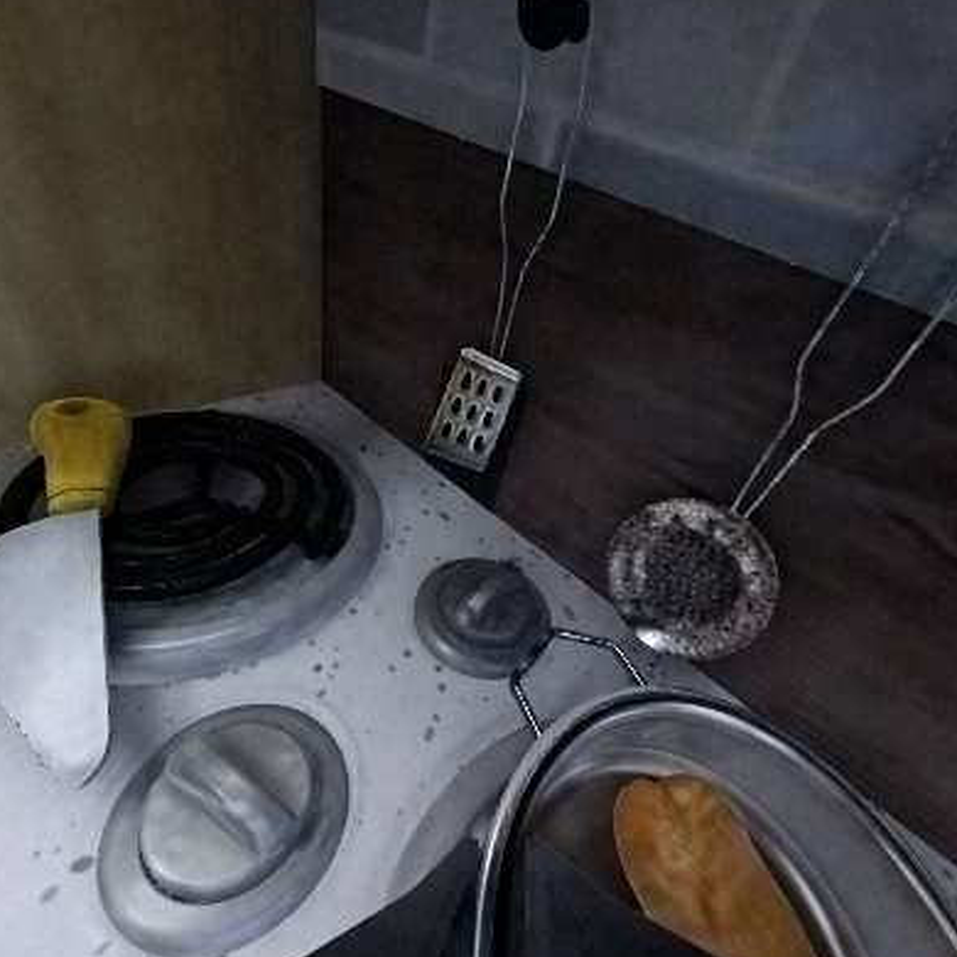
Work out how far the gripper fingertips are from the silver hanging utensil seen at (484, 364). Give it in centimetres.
approx 15.2 cm

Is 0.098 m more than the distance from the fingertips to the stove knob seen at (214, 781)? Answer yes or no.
Yes

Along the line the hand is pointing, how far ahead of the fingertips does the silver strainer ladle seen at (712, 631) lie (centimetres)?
About 6.7 cm.

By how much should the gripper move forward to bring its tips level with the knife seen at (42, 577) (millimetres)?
47 mm more.

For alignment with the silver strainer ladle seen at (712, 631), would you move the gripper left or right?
My answer: right.

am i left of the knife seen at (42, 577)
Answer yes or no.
No

